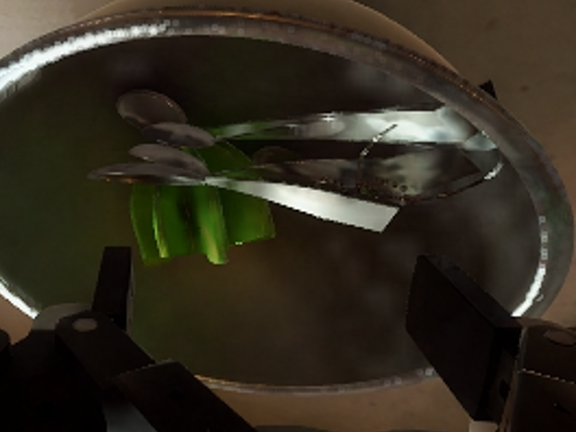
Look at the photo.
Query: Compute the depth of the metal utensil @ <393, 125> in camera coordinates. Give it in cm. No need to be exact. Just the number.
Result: 20
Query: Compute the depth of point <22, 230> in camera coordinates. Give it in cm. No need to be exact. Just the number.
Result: 24
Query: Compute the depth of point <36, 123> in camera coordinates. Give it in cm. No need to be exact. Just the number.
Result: 23
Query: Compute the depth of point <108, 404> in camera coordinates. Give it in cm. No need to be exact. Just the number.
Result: 9
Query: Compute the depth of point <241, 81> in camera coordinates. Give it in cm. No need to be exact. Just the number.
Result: 25
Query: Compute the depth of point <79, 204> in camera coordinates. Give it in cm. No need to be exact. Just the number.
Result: 27
